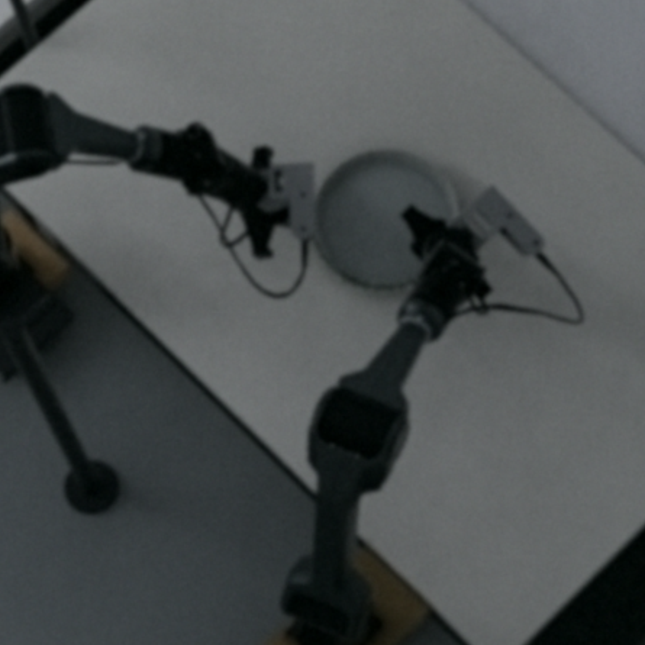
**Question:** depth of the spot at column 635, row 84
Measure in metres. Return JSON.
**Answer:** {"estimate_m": 3.11}

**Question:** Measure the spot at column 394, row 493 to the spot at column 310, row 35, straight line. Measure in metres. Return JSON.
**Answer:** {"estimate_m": 0.63}

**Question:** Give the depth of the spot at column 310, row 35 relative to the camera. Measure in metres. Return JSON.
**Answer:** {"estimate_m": 3.36}

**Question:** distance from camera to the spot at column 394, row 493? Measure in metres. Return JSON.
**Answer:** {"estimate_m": 3.15}

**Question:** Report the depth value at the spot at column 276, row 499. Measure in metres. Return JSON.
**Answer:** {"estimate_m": 3.19}

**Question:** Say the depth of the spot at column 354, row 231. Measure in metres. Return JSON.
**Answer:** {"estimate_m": 3.24}

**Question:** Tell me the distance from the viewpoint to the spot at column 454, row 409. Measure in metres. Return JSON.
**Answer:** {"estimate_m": 3.18}

